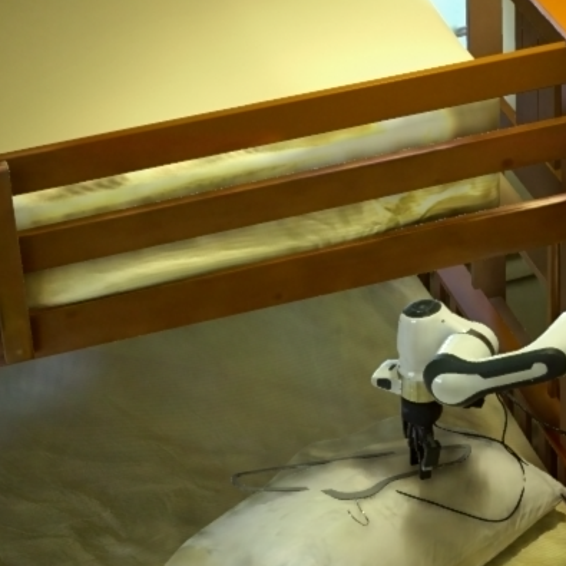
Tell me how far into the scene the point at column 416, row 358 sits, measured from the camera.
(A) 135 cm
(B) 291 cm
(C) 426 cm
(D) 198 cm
C
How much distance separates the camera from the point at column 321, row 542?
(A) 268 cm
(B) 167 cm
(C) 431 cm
C
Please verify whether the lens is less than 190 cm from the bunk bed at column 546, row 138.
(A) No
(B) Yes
A
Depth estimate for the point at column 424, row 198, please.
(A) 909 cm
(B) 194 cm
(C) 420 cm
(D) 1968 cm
C
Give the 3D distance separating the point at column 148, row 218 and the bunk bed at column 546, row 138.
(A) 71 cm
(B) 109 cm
A
